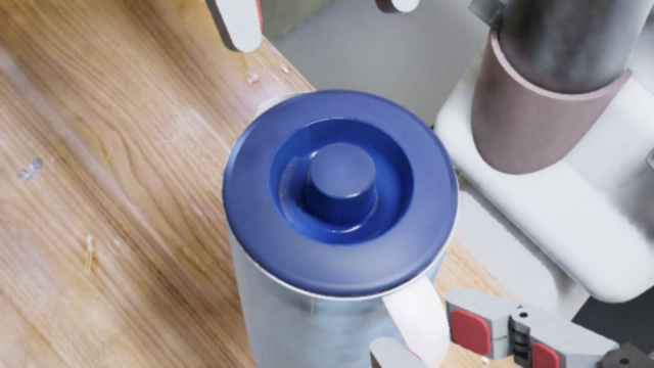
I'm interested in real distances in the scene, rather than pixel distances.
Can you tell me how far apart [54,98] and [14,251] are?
16.6 centimetres

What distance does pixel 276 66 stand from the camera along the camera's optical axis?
115.7 centimetres

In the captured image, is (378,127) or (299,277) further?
(378,127)

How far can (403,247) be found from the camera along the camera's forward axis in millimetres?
758

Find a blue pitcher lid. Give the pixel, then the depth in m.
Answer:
(371,175), 0.766 m

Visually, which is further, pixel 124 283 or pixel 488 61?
pixel 488 61

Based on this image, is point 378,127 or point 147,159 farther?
point 147,159

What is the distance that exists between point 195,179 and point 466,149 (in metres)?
0.393

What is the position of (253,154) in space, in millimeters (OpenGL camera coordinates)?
(-49, 20, -788)

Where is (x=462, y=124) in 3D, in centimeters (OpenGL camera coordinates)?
(15.7, 6.9, -135.5)

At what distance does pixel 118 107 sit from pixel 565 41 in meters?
0.436

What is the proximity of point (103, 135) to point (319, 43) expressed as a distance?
1.181m

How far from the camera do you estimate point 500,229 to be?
1394 millimetres

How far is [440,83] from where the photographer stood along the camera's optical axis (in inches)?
87.29

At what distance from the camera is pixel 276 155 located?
0.789 m

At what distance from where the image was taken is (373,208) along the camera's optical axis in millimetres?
795

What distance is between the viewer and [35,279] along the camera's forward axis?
103.3cm

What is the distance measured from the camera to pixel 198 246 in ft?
3.462
